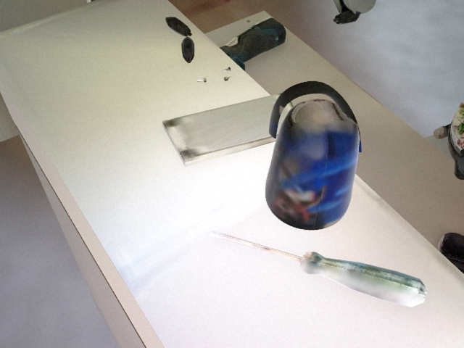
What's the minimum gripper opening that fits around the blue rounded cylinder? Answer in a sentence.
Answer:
To grasp the blue rounded cylinder, the gripper must open about 87 mm.
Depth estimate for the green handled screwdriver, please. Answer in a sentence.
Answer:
The green handled screwdriver has a depth from the camera of 505 mm.
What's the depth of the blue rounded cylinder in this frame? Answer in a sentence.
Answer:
Along the camera's viewing axis, the blue rounded cylinder is 528 mm out.
